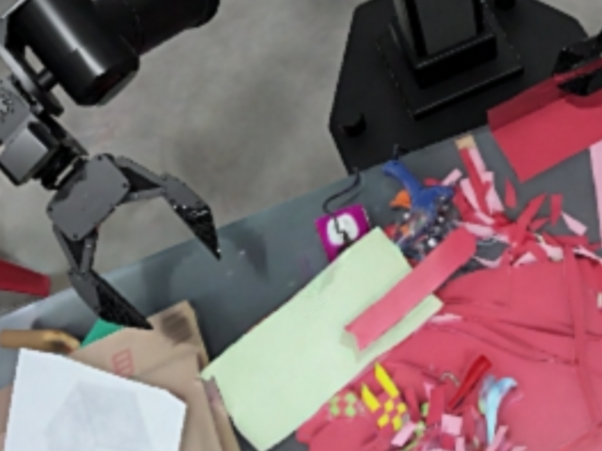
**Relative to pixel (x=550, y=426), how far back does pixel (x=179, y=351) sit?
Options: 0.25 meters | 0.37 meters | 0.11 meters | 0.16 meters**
0.16 meters

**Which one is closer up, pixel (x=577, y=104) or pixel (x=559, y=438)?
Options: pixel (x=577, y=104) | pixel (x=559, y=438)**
pixel (x=559, y=438)

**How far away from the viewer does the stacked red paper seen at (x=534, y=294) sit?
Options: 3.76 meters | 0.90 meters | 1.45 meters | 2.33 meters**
0.90 meters

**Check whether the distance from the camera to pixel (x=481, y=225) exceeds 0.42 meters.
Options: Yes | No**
Yes

